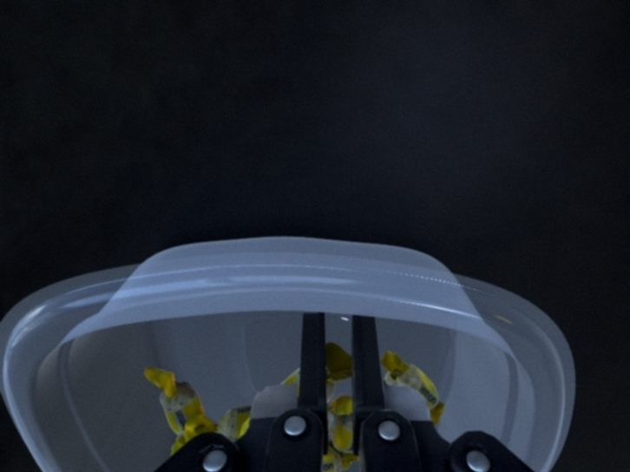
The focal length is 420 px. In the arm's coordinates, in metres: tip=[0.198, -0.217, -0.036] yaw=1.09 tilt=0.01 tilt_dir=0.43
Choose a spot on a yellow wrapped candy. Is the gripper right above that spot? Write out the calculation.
Yellow wrapped candy: at (173, 394)
Spot straight below the gripper: (337, 276)
Gap right in the picture ≈ -0.071 m
Gap up in the picture ≈ -0.052 m
Picture right, in the arm's axes = (cos(yaw), sin(yaw)) = (cos(1.09), sin(1.09)) = (0.462, 0.887)
Picture up, in the arm's axes = (-sin(yaw), cos(yaw)) = (-0.887, 0.462)
Move = gap right × picture right + gap up × picture up = -0.071 × (0.462, 0.887) + (-0.052) × (-0.887, 0.462) = (0.013, -0.087) m
Goal = tip + move = (0.198, -0.217) + (0.013, -0.087) = (0.211, -0.304) m
Distance to move = √(0.013² + (-0.087)²) = 0.088 m
Lined up (within 0.02 m)? 0.088 ≥ 0.02, so no
